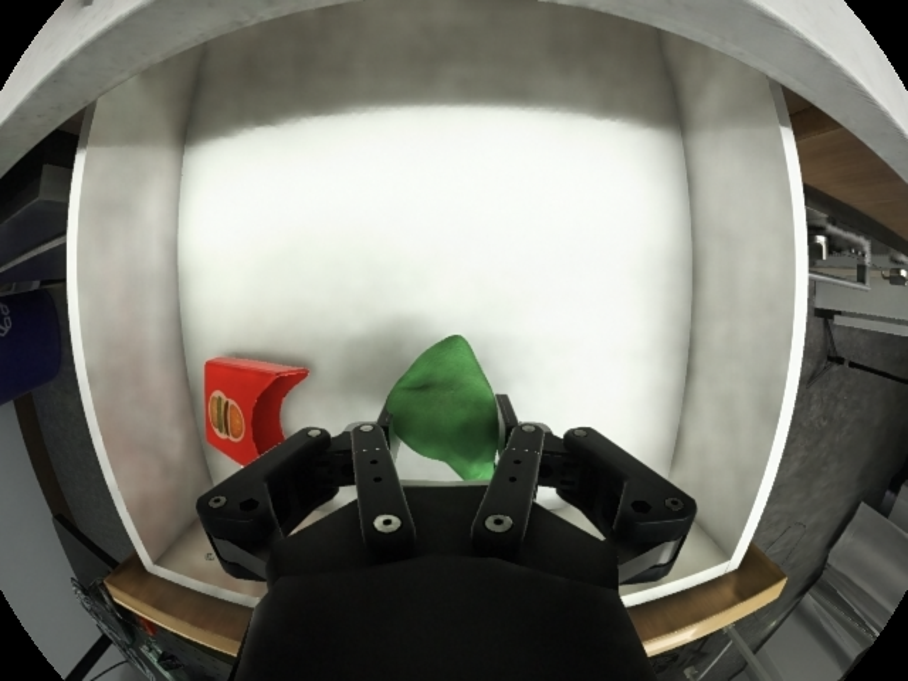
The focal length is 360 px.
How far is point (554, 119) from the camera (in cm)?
19.0
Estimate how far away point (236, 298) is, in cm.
20.5
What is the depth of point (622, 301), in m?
0.210
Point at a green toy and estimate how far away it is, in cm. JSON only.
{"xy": [466, 424], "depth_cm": 13.9}
